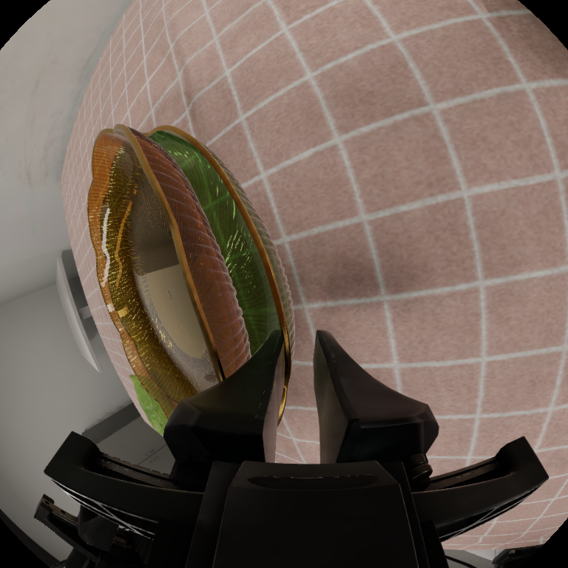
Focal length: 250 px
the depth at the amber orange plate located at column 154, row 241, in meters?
0.170 m

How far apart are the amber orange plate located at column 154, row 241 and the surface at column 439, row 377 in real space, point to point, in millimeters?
204 mm

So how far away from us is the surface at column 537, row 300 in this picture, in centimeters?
7.2 cm

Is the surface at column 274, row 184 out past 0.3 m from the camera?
no

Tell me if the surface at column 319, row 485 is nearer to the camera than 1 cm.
no

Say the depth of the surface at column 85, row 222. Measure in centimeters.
37.6 cm

